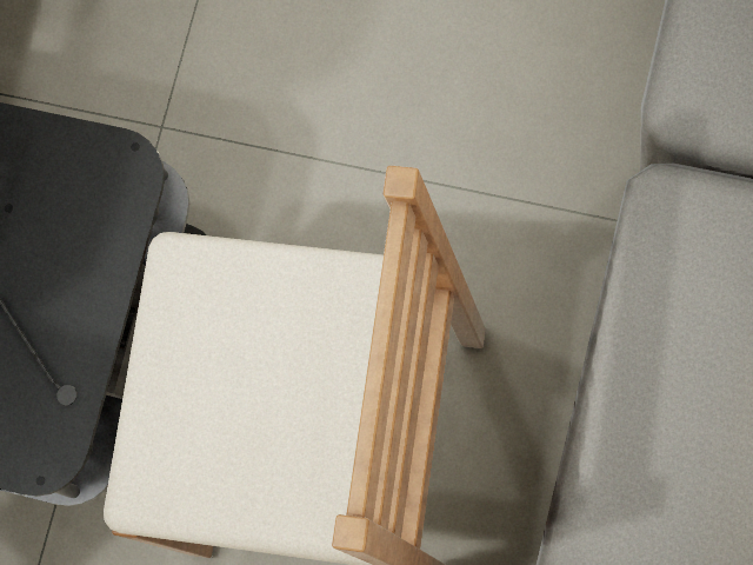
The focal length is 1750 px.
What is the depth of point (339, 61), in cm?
289.6
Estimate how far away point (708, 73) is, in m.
2.348
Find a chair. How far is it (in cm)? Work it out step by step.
Location: (306, 444)
Edge pixels: (134, 332), (442, 385)
Size in the image = √((442 - 134)² + (385 - 332)²) = 313 px
Actual size ≈ 41.7 cm
Depth = focal length × actual size / size in the image = 1750 × 41.7 / 313 = 233.1 cm
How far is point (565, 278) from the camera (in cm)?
276.3
